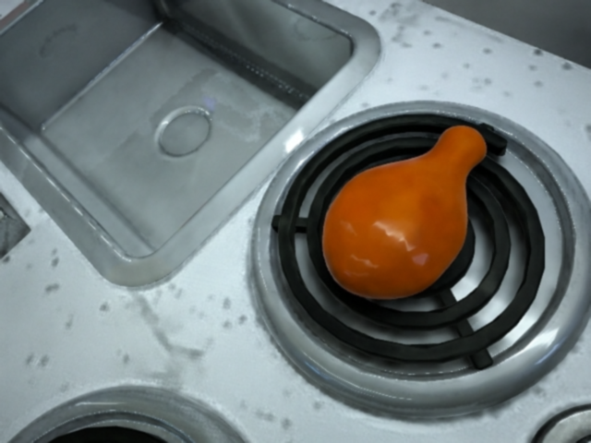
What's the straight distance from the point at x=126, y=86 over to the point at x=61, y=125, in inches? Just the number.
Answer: 2.3
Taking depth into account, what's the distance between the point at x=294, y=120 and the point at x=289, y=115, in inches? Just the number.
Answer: 3.8
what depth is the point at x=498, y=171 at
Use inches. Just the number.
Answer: 7.5
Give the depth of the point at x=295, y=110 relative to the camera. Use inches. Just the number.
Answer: 13.4
